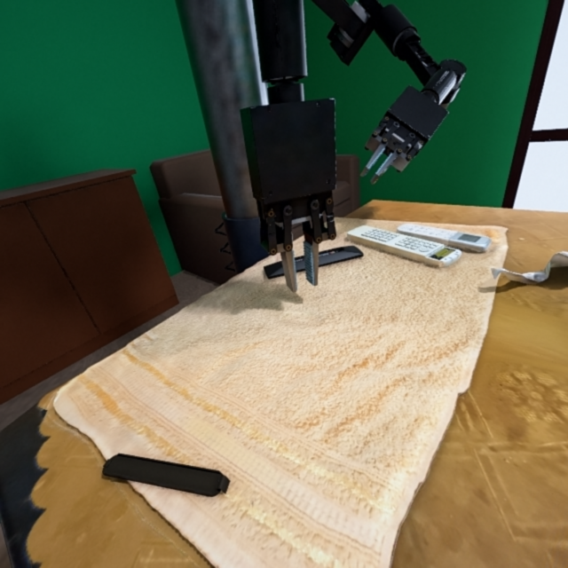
- What's the distance from my viewpoint to the crumpled white strip located at [530, 279], in m? Leave out the unit.
= 0.400
- Work out how far the white remote located at [366, 234] is from the camera's viewpoint. Measure in m. Leave out the unit.
= 0.585
- How much more distant from the viewpoint is the long black slab located at [343, 256] than the point at [408, 477], in m? Leave out the unit.
= 0.309
- I need to know if the point at [317, 532] is closer than 0.4 meters to the camera. Yes or no?
= yes
